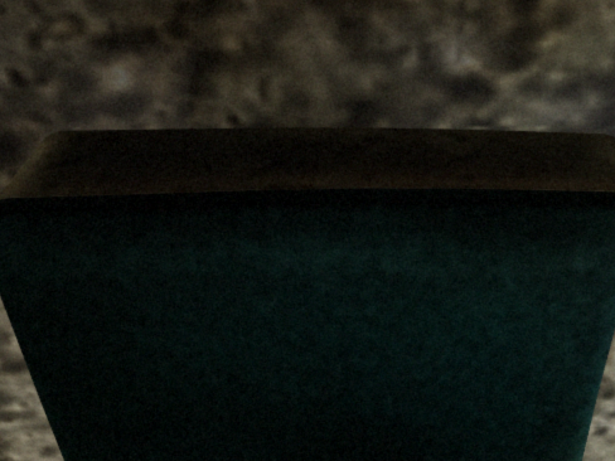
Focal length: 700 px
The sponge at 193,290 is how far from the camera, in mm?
Approximately 78 millimeters
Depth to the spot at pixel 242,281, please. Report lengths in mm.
Approximately 77 millimeters
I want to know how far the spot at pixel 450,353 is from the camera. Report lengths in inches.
Approximately 3.2 inches
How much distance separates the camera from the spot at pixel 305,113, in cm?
Approximately 14.2 centimeters
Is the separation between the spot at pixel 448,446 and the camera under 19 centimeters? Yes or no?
Yes
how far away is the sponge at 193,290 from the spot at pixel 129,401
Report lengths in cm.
Approximately 2.0 centimeters
